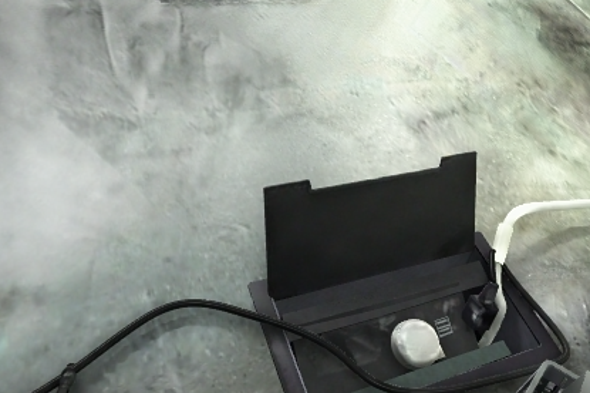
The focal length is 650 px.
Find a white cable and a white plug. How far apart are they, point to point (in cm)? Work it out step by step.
White cable: at (505, 234), depth ~ 59.1 cm
White plug: at (413, 335), depth ~ 51.8 cm
Offset across the image ~ 10.9 cm
Depth offset = 59.1 - 51.8 = 7.3 cm
Distance = sqrt(offset across the image**2 + depth offset**2) = sqrt(10.9**2 + 7.3**2) = 13.1 cm
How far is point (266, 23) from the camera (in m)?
0.82
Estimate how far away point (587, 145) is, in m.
0.78
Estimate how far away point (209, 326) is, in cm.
48.5
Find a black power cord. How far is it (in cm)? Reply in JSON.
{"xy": [60, 382], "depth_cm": 41.7}
